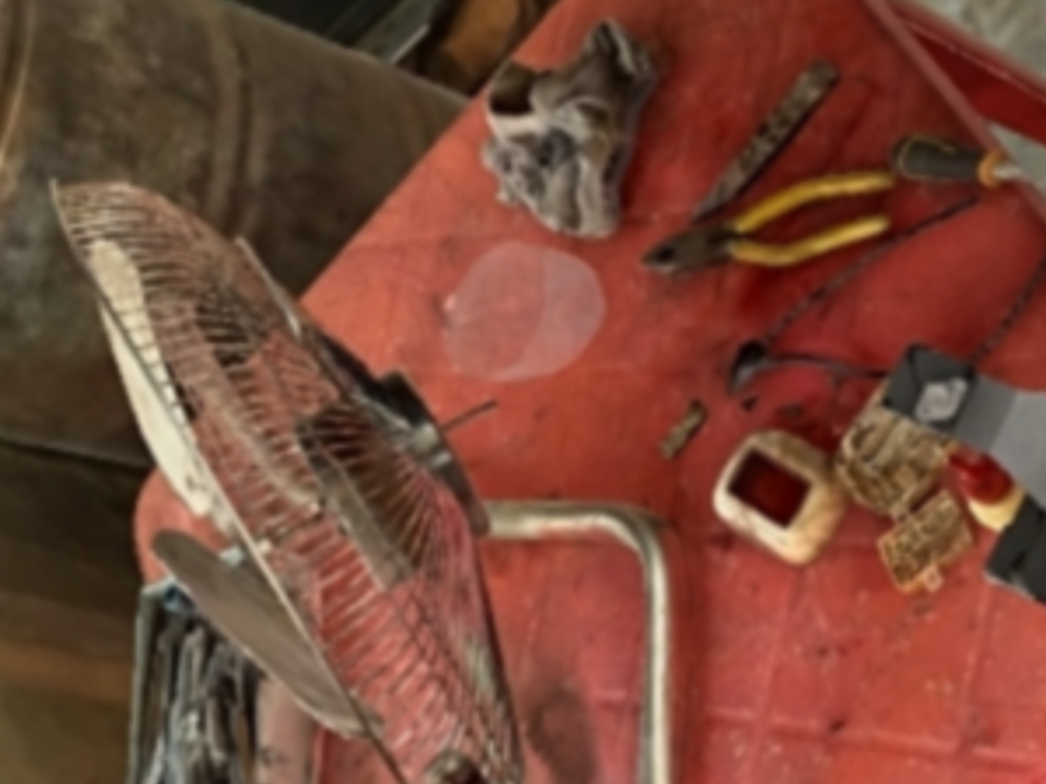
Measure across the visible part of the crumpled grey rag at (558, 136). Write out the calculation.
Physical span ≈ 11.9 cm
Edge pixels: (538, 212), (585, 38)
Span in pixels = √((585 − 538)² + (212 − 38)²) = 180 px
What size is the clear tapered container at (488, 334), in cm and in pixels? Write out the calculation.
Physical span ≈ 10.5 cm
Edge pixels: (447, 311), (605, 311)
Span in pixels = 605 − 447 = 158 px
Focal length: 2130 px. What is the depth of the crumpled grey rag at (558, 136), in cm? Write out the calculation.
Distance from the camera = focal length × physical span / span in pixels = 2130 × 11.9 / 180 = 140.8 cm
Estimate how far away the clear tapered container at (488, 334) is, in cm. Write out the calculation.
Distance from the camera = focal length × physical span / span in pixels = 2130 × 10.5 / 158 = 141.6 cm
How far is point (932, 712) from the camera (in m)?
1.073
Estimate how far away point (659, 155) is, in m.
1.360
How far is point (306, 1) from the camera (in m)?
2.683
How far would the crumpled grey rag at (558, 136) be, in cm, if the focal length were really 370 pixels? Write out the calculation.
Distance from the camera = focal length × physical span / span in pixels = 370 × 11.9 / 180 = 24.5 cm
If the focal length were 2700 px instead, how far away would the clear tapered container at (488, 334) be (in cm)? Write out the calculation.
Distance from the camera = focal length × physical span / span in pixels = 2700 × 10.5 / 158 = 179.4 cm
